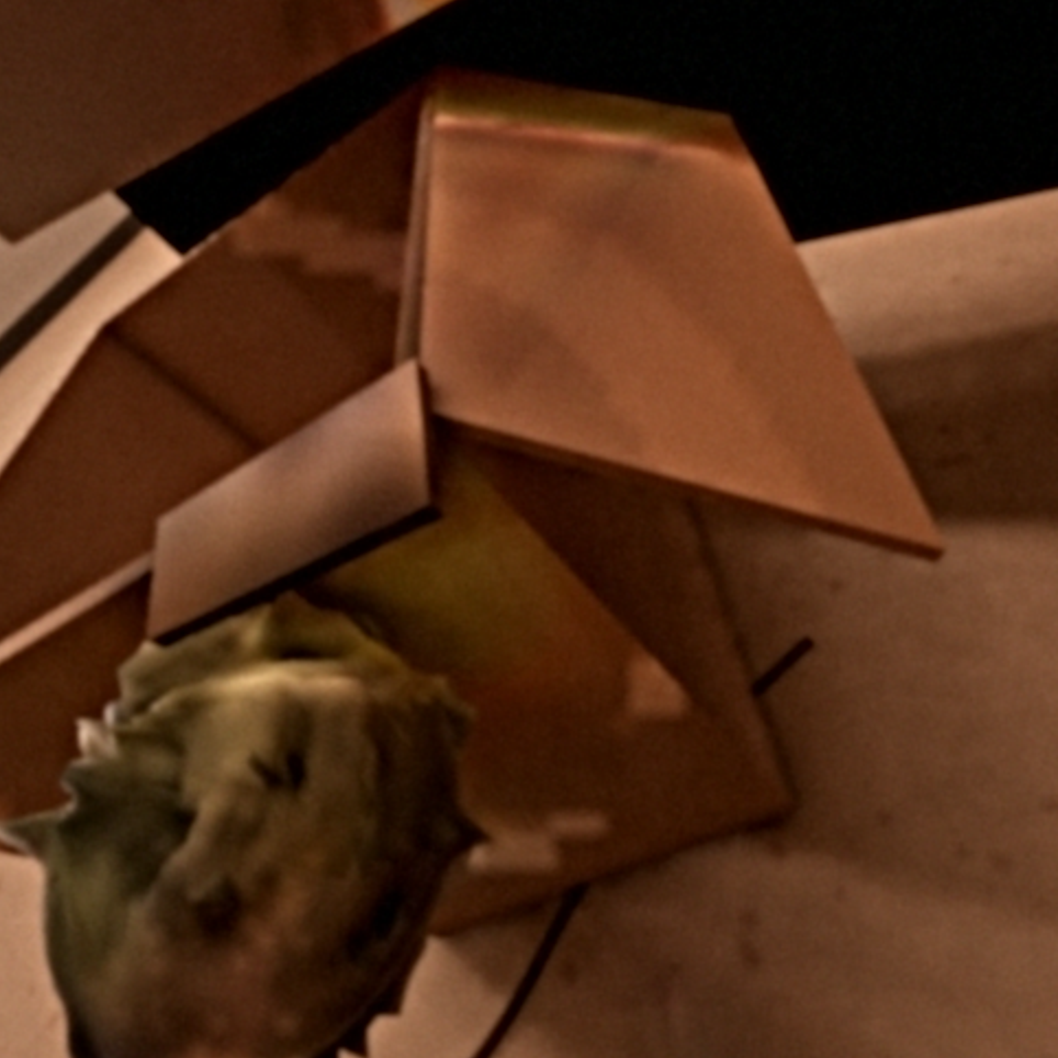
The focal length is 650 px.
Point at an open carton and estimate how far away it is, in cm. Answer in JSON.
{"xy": [369, 328], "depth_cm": 39.4}
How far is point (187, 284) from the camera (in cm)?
35.5
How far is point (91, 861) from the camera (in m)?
0.105
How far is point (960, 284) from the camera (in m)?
0.477
